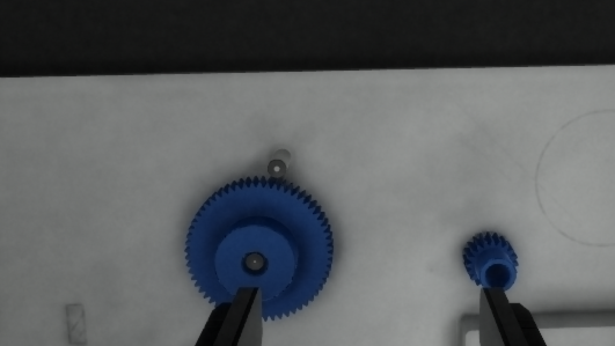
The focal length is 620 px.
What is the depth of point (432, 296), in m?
0.277
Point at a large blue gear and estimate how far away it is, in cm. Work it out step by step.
Location: (221, 227)
Endpoints: (190, 226), (331, 266)
Span in pixels = √((331 − 190)² + (266 − 226)²) = 147 px
Actual span ≈ 6.2 cm
Depth = focal length × actual span / span in pixels = 620 × 6.2 / 147 = 26.1 cm
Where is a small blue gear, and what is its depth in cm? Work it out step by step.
Location: (485, 252)
Endpoints: (465, 254), (518, 266)
Span in pixels = √((518 − 465)² + (266 − 254)²) = 54 px
Actual span ≈ 2.3 cm
Depth = focal length × actual span / span in pixels = 620 × 2.3 / 54 = 26.4 cm
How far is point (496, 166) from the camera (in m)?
0.269
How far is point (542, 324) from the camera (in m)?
0.269
